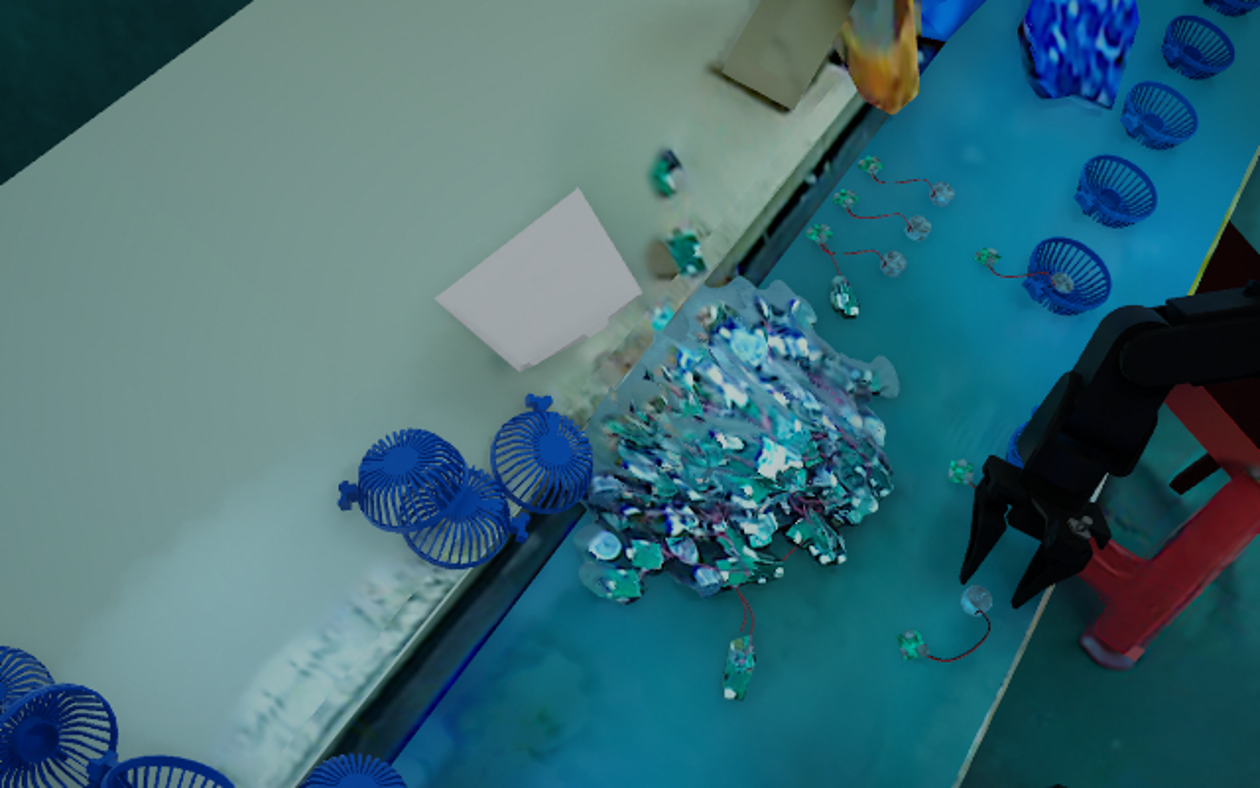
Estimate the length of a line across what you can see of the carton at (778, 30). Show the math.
Physical span: about 8.6 cm
Opposite edges: (750, 15), (824, 56)
Span in pixels = sqrt((824 - 750)^2 + (56 - 15)^2) = 85 px
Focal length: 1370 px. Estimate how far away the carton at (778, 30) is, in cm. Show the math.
Depth = focal length * physical span / span in pixels = 1370 * 8.6 / 85 = 138.6 cm
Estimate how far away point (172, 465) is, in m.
1.03
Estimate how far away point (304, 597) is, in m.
1.00
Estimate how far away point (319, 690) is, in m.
0.97
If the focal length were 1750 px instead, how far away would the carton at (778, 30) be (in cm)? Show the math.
Depth = focal length * physical span / span in pixels = 1750 * 8.6 / 85 = 177.1 cm
